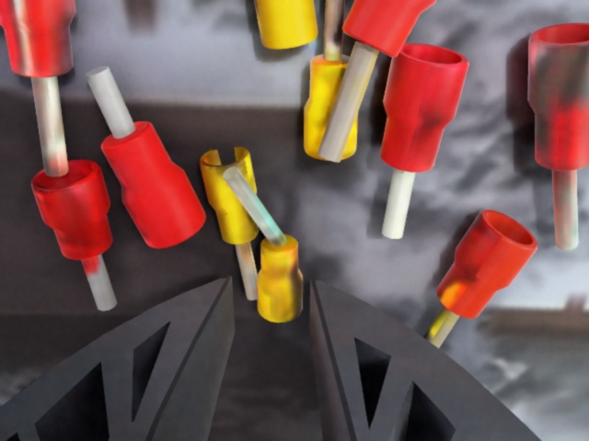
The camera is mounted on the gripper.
In the wrist camera view, aligning the jaws with the surface at (x=552, y=399) takes a move of six centimetres to the right and three centimetres down.
Lining up the fingers on the surface at (x=105, y=38) means moving them two centimetres to the left and five centimetres up.
Seen from the camera, the surface at (x=181, y=266) lies at a depth of twelve centimetres.
